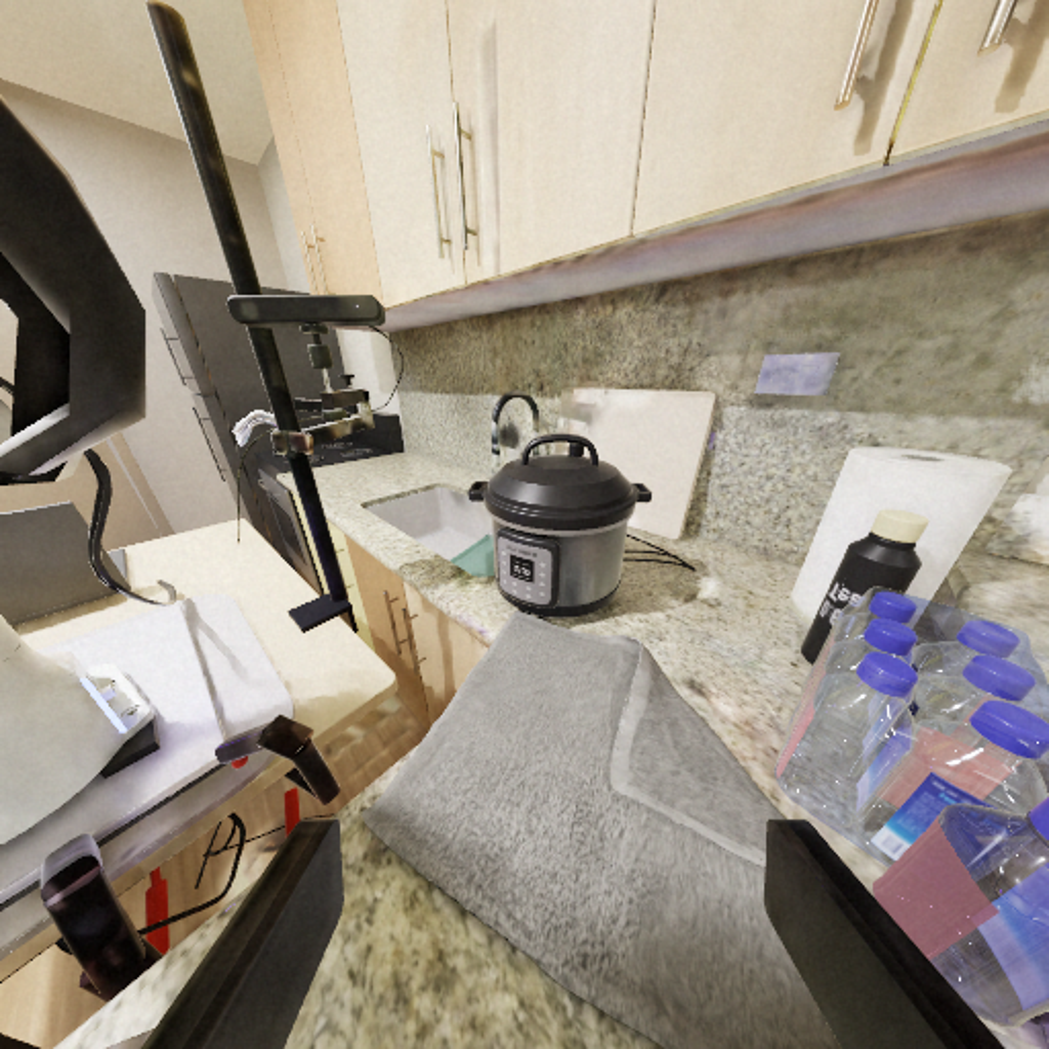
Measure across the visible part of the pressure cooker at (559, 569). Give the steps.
Actual size ≈ 22.3 cm
Endpoints: (494, 568), (620, 570)
Size in the image = √((620 − 494)² + (570 − 568)²) = 126 px
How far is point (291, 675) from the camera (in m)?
0.480
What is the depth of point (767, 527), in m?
0.755
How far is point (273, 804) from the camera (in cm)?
104.6
